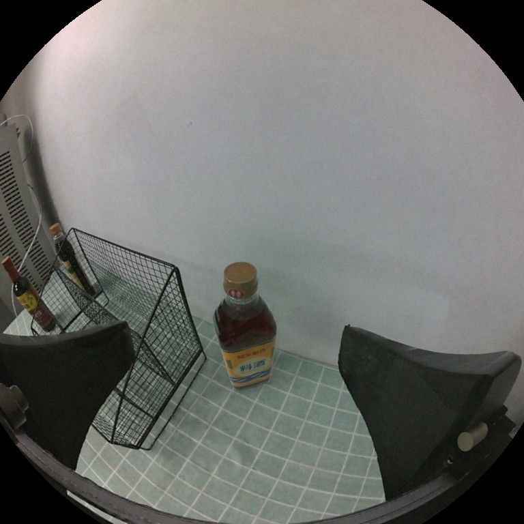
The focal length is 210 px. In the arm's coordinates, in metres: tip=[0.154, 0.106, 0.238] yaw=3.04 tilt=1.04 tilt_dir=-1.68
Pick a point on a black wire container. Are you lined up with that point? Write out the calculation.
Black wire container: at (139, 338)
Where the gripper would land if lowered straight down: (251, 430)
Offset right in the picture ≈ -0.126 m
Offset up in the picture ≈ 0.063 m
Picture right, in the arm's axes = (cos(yaw), sin(yaw)) = (cos(3.04), sin(3.04)) = (-0.995, 0.101)
Picture up, in the arm's axes = (-sin(yaw), cos(yaw)) = (-0.101, -0.995)
Move = offset right × picture right + offset up × picture up = -0.126 × (-0.995, 0.101) + 0.063 × (-0.101, -0.995) = (0.119, -0.075) m
New position = tip + move = (0.154, 0.106) + (0.119, -0.075) = (0.273, 0.031) m
Length of the move = √(0.119² + (-0.075)²) = 0.141 m
Lined up (within 0.02 m)? 0.141 ≥ 0.02, so no
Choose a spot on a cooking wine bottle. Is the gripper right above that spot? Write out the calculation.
Cooking wine bottle: at (243, 340)
Where the gripper would land if lowered straight down: (251, 430)
Offset right in the picture ≈ -0.006 m
Offset up in the picture ≈ 0.078 m
Picture right, in the arm's axes = (cos(yaw), sin(yaw)) = (cos(3.04), sin(3.04)) = (-0.995, 0.101)
Picture up, in the arm's axes = (-sin(yaw), cos(yaw)) = (-0.101, -0.995)
Move = offset right × picture right + offset up × picture up = -0.006 × (-0.995, 0.101) + 0.078 × (-0.101, -0.995) = (-0.002, -0.078) m
New position = tip + move = (0.154, 0.106) + (-0.002, -0.078) = (0.152, 0.028) m
Length of the move = √((-0.002)² + (-0.078)²) = 0.078 m
Lined up (within 0.02 m)? 0.078 ≥ 0.02, so no
